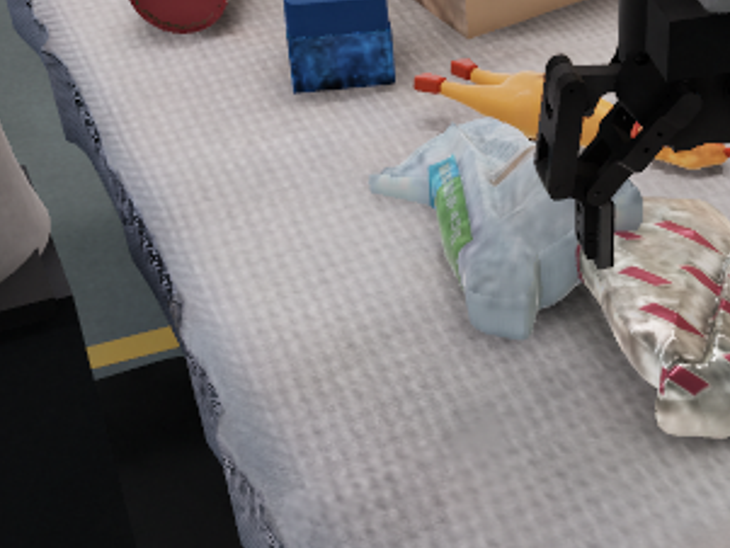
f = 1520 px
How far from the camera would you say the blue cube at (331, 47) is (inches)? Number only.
36.9
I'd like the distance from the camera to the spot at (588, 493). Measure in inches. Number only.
25.8
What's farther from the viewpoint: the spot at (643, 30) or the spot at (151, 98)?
spot at (151, 98)
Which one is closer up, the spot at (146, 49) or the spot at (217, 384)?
spot at (217, 384)
